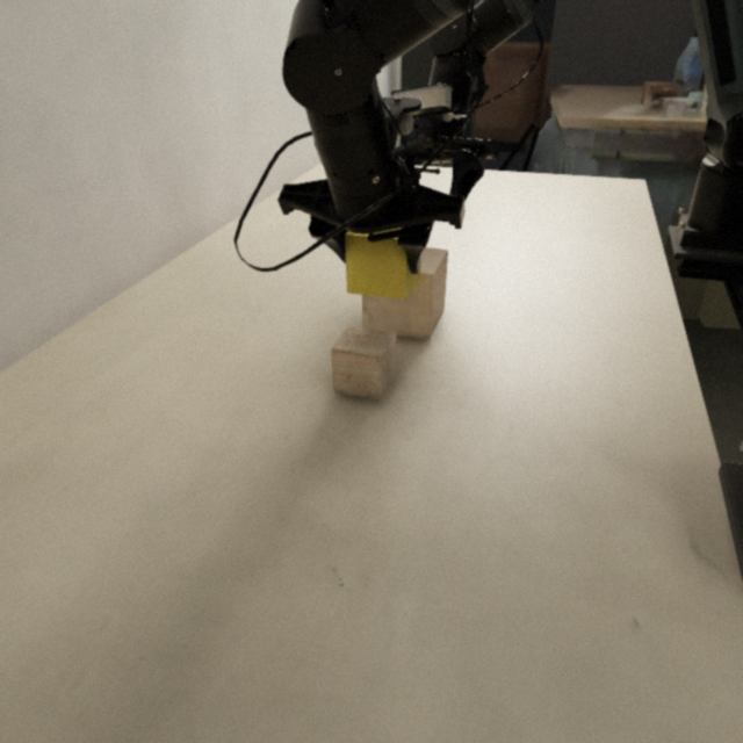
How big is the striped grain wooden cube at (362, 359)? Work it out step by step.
Real size ≈ 6.9 cm
Opposite edges: (358, 396), (367, 328)
Size in pixels = sqrt((367 - 358)^2 + (396 - 328)^2) = 69 px
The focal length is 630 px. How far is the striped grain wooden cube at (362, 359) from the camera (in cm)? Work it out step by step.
Distance = focal length * real size / size in pixels = 630 * 6.9 / 69 = 63.0 cm
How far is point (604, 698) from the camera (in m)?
0.35
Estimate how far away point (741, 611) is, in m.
0.40
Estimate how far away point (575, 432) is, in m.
0.56
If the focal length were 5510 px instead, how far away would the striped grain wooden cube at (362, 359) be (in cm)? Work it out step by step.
Distance = focal length * real size / size in pixels = 5510 * 6.9 / 69 = 551.0 cm
